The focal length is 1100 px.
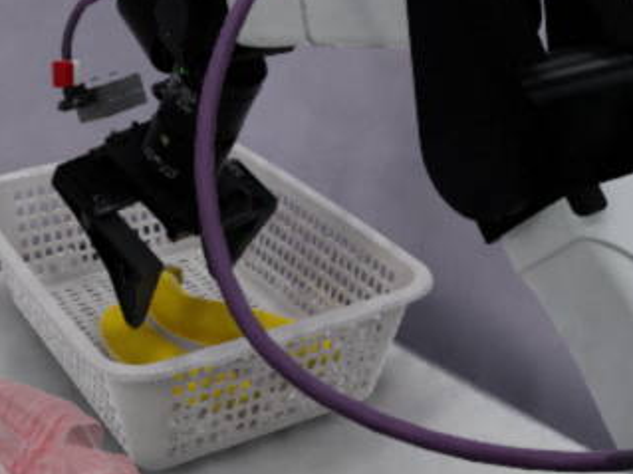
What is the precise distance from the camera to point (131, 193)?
0.757m

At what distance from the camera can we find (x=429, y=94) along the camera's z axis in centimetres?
46.0

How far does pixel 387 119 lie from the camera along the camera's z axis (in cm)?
95.8

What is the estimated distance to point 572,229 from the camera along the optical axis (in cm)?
43.0

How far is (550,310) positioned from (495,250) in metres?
0.450

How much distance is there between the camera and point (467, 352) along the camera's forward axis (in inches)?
38.02

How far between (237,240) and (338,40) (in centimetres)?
29.6

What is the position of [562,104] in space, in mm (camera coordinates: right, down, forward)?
(97, -53, 436)

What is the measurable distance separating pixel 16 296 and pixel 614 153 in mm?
599

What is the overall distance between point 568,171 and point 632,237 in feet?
0.118

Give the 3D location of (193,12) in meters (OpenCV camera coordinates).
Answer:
(-0.071, -0.129, 0.621)

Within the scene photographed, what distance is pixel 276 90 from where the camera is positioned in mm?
1064

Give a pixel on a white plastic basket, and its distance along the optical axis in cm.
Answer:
(141,401), 70.5 cm

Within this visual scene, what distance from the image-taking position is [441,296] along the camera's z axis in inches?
38.20

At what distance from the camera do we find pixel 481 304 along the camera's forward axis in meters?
0.936
